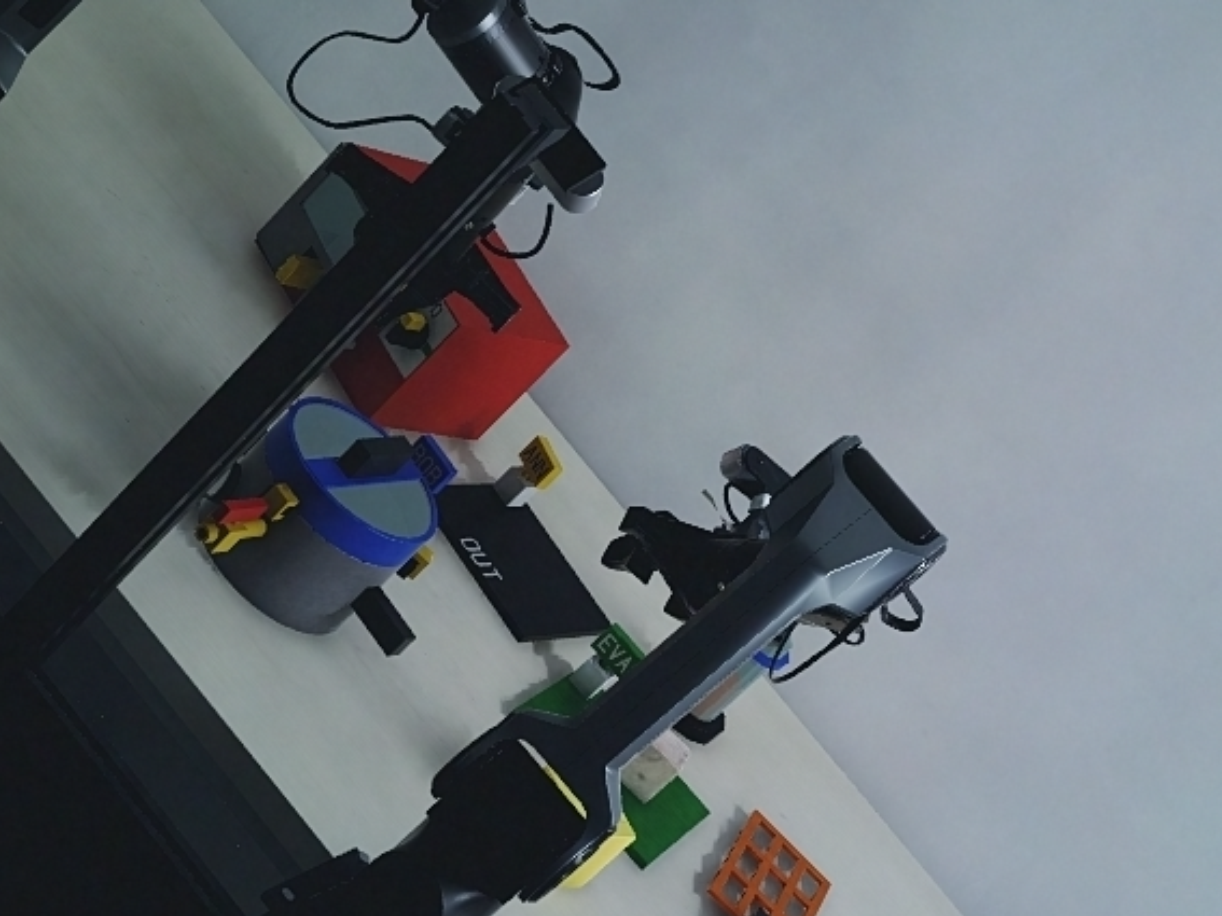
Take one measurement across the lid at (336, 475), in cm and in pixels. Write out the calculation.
Physical span: about 13.5 cm
Edge pixels: (265, 442), (437, 522)
Span in pixels = sqrt((437 - 265)^2 + (522 - 442)^2) = 190 px
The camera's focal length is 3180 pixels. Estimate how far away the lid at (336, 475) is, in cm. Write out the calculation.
Depth = focal length * physical span / span in pixels = 3180 * 13.5 / 190 = 225.9 cm
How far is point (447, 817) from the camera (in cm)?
191.4
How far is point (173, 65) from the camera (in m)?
2.665
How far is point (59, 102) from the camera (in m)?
2.476
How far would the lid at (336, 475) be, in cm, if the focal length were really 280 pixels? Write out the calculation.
Depth = focal length * physical span / span in pixels = 280 * 13.5 / 190 = 19.9 cm
